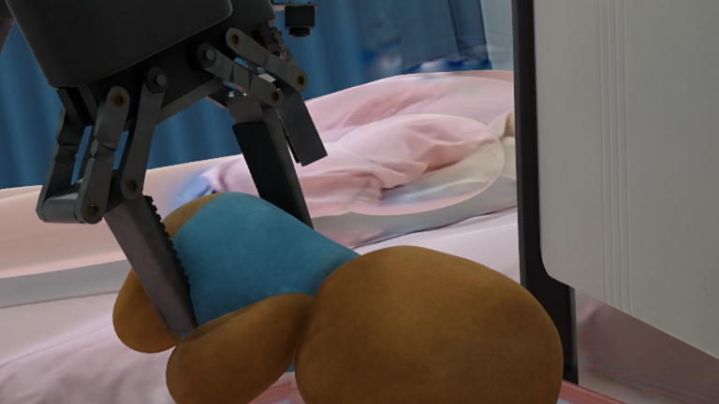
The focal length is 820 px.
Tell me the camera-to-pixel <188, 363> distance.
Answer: 31.5 cm.
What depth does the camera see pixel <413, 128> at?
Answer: 120.0 cm.
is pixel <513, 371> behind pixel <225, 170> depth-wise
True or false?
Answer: False.
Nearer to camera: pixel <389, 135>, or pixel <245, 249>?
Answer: Pixel <245, 249>.
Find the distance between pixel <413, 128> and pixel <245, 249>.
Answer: 87.2 cm.
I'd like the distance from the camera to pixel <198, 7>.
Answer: 33.6 cm.
